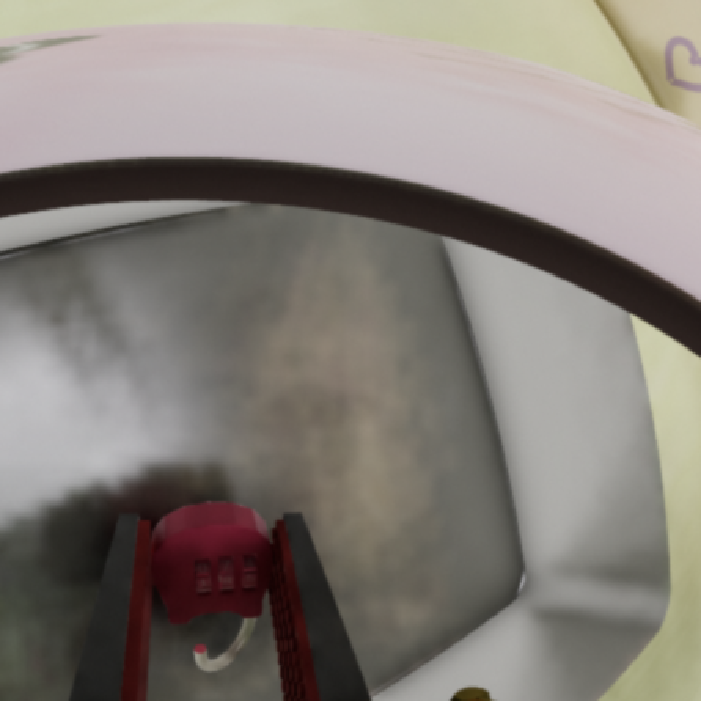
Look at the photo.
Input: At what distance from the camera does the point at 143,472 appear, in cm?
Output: 14.9 centimetres, roughly.
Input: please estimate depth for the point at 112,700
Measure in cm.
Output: Approximately 7.9 centimetres.
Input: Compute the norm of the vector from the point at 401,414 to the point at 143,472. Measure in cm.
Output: Around 9.4 centimetres.
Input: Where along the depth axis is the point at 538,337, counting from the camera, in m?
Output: Its depth is about 0.206 metres.
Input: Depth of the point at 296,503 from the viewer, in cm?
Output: Approximately 17.5 centimetres.
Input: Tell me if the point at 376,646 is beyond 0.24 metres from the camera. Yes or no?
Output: No.
